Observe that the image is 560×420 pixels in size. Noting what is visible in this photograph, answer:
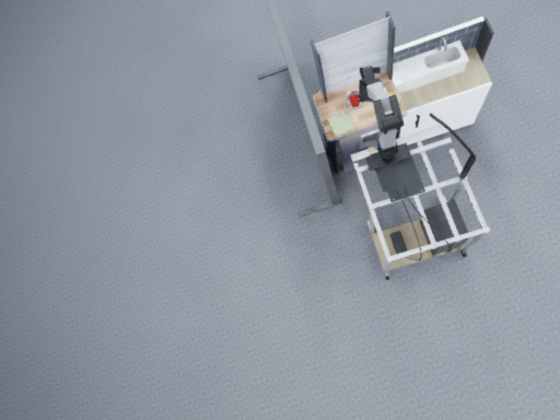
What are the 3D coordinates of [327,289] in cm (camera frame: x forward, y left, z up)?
(264.5, -27.8, -46.3)

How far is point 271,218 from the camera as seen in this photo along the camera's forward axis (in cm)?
282.6

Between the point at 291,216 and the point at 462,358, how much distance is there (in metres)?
1.235

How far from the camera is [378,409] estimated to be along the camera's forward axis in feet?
7.965

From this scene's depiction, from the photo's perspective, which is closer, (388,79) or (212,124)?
(388,79)

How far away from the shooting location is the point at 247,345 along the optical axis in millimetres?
2654

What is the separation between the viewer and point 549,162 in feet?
8.466

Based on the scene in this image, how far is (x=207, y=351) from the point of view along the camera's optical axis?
2.692 m

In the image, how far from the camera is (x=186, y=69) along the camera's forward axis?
127.64 inches

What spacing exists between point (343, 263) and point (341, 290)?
0.160 m

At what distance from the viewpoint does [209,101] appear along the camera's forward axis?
10.288 ft

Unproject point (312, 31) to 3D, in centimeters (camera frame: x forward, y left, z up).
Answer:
(311.6, -22.2, 123.0)

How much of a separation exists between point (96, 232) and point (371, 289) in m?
1.837

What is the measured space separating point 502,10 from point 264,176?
1.845 meters

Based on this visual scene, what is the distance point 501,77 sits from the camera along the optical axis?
2.765 m

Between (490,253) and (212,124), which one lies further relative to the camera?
(212,124)

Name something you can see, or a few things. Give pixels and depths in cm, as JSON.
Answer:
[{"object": "green folded cloth", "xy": [340, 125], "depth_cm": 223.3}]
